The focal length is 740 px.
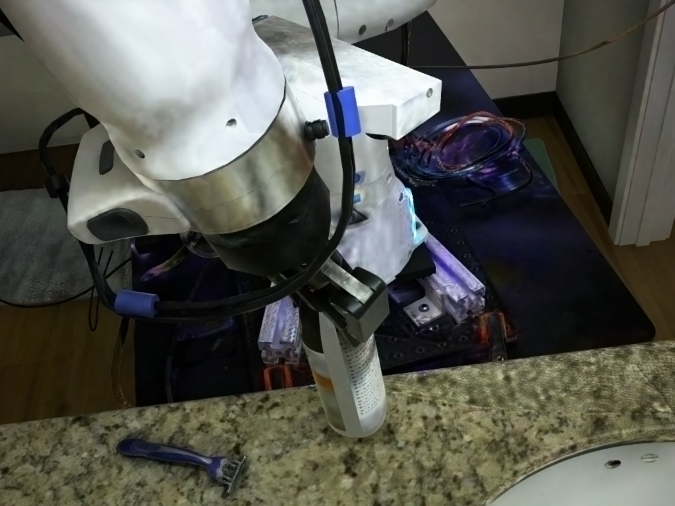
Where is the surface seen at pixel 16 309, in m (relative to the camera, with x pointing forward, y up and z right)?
(2.049, -0.158, -0.887)

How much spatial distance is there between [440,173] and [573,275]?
0.876 feet

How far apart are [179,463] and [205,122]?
435 mm

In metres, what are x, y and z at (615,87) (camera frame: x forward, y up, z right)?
(1.822, 0.406, 0.683)

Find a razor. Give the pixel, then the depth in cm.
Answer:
(127, 447), 66.7 cm

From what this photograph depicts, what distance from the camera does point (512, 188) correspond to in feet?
3.441

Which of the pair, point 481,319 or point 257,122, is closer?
point 257,122

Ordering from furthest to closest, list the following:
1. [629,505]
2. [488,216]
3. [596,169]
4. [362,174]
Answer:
[596,169], [488,216], [362,174], [629,505]

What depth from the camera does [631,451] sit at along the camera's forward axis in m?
0.648

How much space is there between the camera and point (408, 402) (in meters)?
0.678

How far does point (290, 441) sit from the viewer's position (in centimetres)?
66.4

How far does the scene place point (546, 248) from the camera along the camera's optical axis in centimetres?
95.7

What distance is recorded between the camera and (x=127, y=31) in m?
0.263

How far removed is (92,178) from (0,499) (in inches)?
16.46

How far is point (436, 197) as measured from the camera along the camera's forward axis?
104.2 centimetres

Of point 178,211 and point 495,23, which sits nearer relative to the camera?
point 178,211

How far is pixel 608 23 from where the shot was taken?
5.945 ft

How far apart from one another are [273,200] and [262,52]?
0.070 meters
